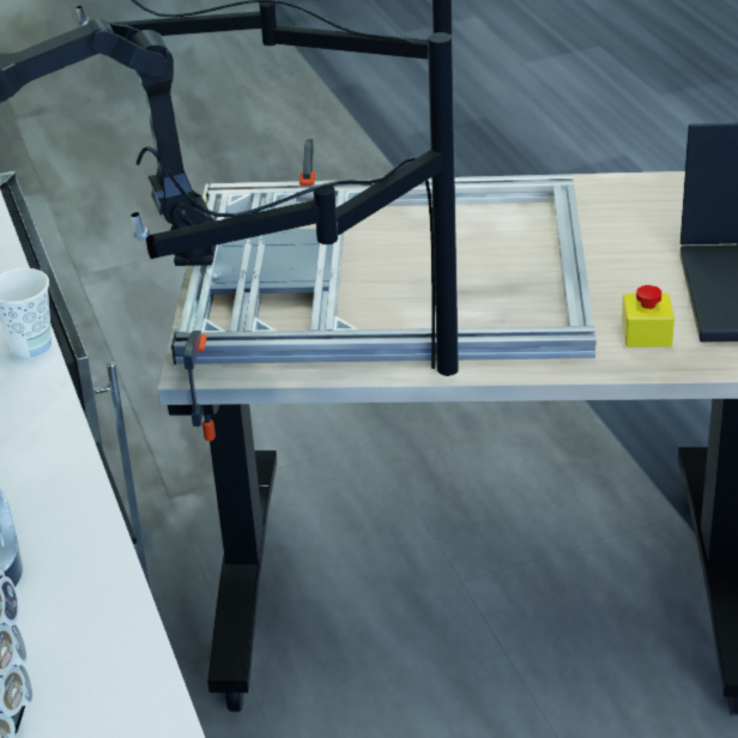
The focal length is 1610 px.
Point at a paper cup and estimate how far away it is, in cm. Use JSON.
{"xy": [20, 328], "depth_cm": 230.1}
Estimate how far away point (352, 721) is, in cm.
283.3
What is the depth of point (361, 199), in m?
2.095
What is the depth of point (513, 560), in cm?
313.4
